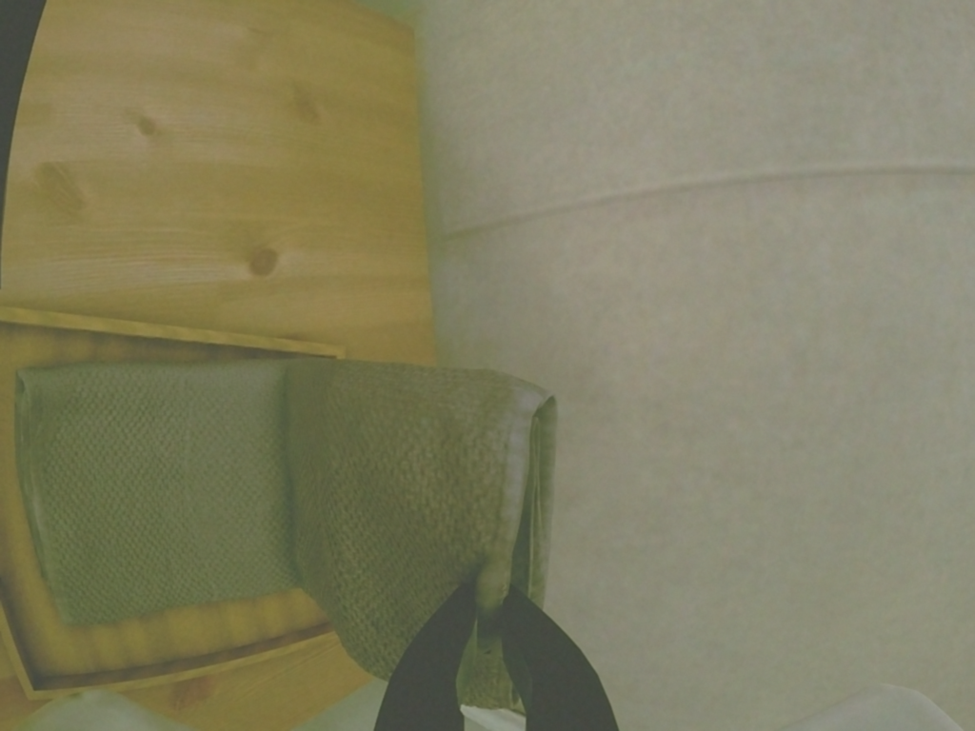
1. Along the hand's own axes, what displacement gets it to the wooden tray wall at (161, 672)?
left by 238 mm / down by 132 mm / forward by 42 mm
